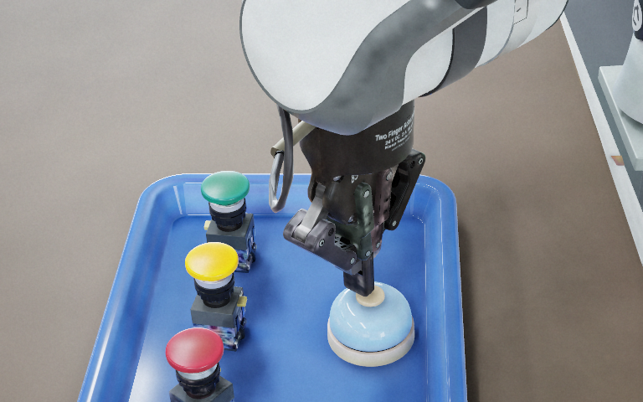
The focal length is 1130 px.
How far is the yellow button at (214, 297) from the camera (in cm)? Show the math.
Real size ≈ 3.6 cm
Edge pixels: (194, 300), (243, 294)
Size in the image = sqrt((243 - 194)^2 + (300 - 294)^2) = 49 px
Distance = focal length * real size / size in the image = 1130 * 3.6 / 49 = 83.0 cm
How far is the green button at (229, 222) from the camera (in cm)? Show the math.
Real size ≈ 3.9 cm
Edge pixels: (204, 225), (253, 220)
Size in the image = sqrt((253 - 204)^2 + (225 - 220)^2) = 49 px
Distance = focal length * real size / size in the image = 1130 * 3.9 / 49 = 89.9 cm
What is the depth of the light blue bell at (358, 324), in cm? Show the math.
Real size ≈ 6.3 cm
Edge pixels: (327, 324), (414, 324)
Size in the image = 414 - 327 = 87 px
Distance = focal length * real size / size in the image = 1130 * 6.3 / 87 = 81.8 cm
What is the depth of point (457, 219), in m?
0.944
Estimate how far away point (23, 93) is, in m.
1.132
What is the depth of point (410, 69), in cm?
51.3
